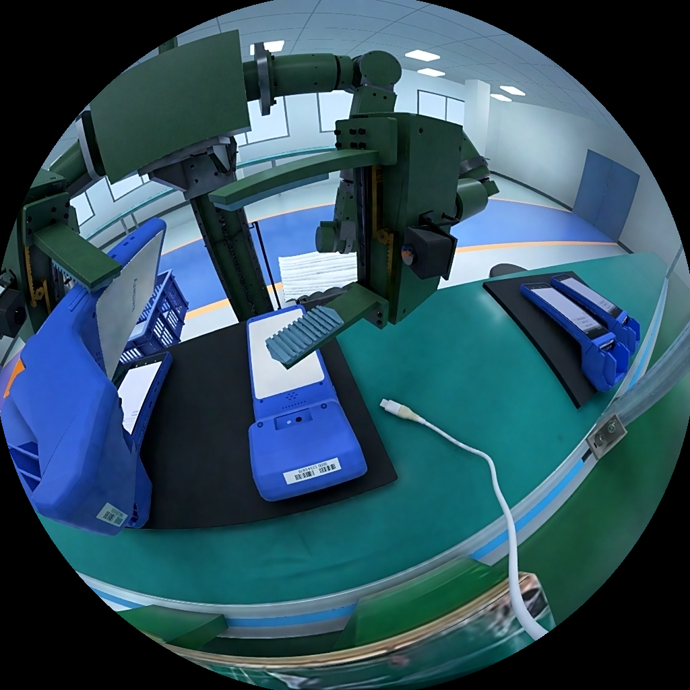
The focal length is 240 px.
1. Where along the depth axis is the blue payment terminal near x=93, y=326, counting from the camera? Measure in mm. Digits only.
77
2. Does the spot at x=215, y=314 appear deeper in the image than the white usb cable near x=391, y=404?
yes
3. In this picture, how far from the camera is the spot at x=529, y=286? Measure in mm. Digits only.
319
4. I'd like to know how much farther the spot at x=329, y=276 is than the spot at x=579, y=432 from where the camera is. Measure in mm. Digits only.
1032
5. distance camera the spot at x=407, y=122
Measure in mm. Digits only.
82
